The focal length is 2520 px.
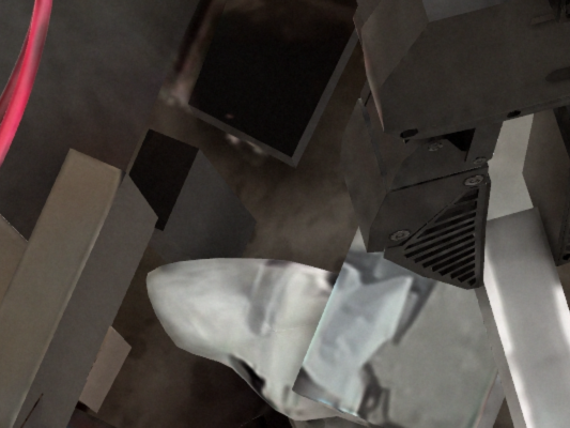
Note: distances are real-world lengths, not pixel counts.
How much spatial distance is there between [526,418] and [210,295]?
14.5 cm

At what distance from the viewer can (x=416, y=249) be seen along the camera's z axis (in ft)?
1.977

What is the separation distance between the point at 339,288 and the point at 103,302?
0.077 meters

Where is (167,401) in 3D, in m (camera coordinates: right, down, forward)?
(-0.038, 0.061, 0.814)

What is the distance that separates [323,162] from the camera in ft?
2.706

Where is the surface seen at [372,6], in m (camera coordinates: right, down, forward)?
(0.017, -0.039, 0.479)

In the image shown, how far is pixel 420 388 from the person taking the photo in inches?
28.40

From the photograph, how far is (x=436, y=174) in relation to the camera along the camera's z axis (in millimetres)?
565

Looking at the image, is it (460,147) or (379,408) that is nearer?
(460,147)

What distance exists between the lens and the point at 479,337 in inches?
28.46

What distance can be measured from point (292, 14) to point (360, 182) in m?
0.242

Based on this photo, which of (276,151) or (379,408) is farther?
(276,151)

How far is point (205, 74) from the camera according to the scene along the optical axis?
81.7 centimetres

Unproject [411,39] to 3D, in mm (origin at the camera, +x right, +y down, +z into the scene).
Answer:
(23, -32, 465)

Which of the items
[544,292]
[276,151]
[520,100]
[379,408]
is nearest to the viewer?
[520,100]

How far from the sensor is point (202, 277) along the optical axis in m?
0.744

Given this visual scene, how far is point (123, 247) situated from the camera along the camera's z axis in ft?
2.256

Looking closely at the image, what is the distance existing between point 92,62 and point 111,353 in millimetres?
148

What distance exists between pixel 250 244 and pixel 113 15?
0.091 metres

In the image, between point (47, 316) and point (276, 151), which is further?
point (276, 151)

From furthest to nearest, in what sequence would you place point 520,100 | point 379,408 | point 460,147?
point 379,408
point 460,147
point 520,100

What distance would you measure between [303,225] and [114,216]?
0.544 ft

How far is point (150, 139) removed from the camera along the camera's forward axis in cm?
72.0
